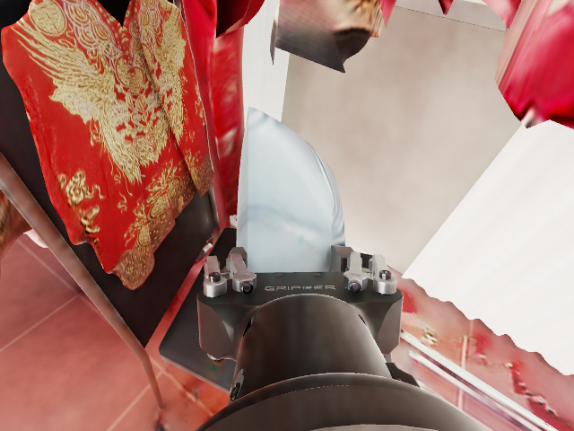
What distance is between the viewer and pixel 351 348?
2.64 inches

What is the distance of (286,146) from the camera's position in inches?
8.52

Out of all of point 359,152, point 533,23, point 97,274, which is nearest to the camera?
point 533,23

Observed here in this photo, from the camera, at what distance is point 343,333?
2.88 inches

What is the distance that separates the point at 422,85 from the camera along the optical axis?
0.781 metres

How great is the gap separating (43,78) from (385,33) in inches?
33.40

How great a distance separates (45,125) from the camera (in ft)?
0.655

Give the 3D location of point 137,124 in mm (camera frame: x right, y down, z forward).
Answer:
(-170, -104, 305)

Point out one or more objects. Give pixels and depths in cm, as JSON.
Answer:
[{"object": "red gold embroidered jacket", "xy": [114, 145], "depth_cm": 26.8}]

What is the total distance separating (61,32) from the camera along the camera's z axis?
0.200 metres

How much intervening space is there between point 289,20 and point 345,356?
1.117 feet

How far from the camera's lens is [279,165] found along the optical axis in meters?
0.204

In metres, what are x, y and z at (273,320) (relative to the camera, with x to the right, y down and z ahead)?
(-0.004, 0.032, 0.083)

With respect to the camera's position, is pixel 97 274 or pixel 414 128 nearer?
pixel 97 274

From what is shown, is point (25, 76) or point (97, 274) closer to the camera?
point (25, 76)

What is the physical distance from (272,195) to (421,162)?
0.857m

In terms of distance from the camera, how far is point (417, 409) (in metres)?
0.038

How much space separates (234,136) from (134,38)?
0.921 feet
